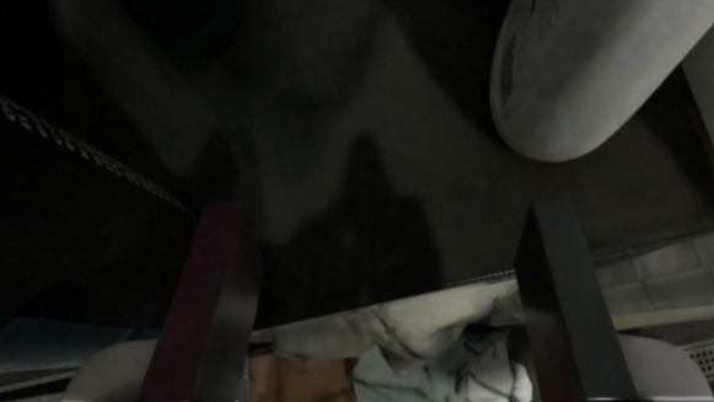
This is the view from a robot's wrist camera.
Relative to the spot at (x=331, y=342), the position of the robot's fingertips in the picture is higher.
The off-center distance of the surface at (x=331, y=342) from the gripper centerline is 0.035 metres left.
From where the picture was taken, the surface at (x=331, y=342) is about 0.315 metres away.
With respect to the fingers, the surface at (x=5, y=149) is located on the left.
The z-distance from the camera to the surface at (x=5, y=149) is 0.108 metres.
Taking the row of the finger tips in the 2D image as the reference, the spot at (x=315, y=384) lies below it.
